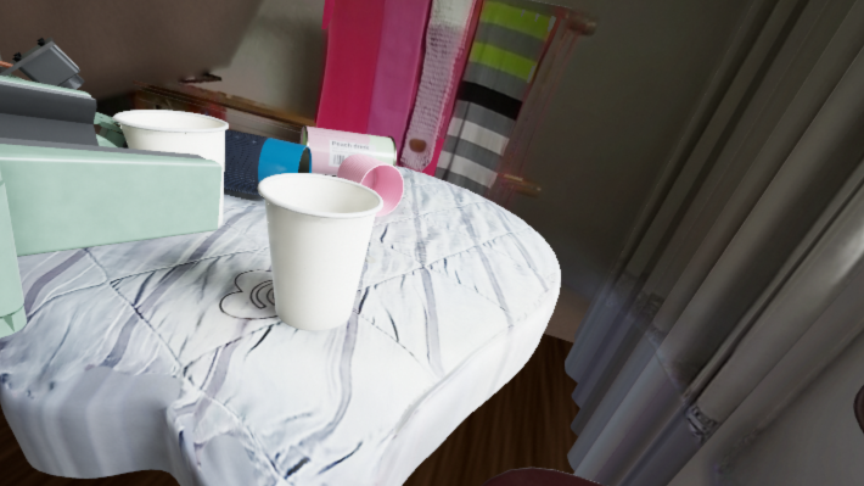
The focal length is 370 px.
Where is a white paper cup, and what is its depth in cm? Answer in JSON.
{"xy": [324, 279], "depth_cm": 21.5}
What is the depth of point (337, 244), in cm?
20.5
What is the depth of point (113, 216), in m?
0.10
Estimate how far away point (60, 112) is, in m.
0.14
